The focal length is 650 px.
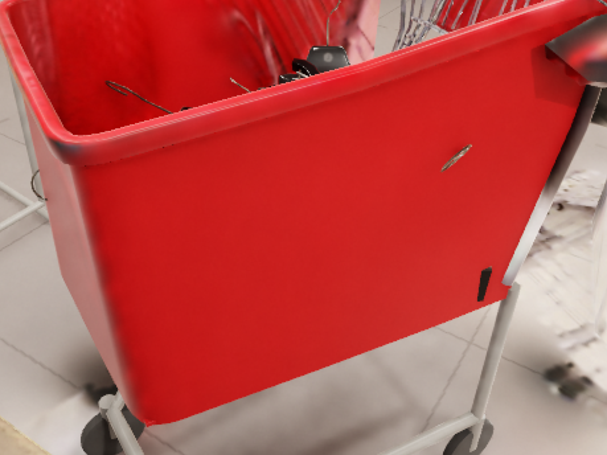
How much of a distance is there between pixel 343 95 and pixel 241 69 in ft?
1.456

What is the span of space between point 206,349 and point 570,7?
589 mm

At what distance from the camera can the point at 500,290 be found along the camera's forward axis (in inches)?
40.98

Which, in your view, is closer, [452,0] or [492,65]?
[492,65]

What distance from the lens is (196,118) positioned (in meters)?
0.599

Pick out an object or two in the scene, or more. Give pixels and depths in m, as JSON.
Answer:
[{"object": "red shopping cart basket", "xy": [353, 249], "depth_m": 0.815}]

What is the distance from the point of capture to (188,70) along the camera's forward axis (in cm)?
101.0

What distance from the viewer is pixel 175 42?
973mm

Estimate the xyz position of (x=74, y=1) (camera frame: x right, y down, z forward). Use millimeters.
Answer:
(-305, -301, 862)

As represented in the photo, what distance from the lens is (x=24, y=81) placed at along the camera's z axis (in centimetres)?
65.4

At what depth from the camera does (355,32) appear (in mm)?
1156

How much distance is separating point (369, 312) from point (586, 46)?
439 millimetres

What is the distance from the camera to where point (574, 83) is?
33.19 inches

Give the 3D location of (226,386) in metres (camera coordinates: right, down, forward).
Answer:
(-0.096, 0.198, 0.845)

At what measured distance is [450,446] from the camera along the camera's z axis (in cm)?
127.4

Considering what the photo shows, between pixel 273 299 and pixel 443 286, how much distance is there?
0.935 feet

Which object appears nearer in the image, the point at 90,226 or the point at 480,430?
the point at 90,226

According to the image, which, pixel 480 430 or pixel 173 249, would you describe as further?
pixel 480 430
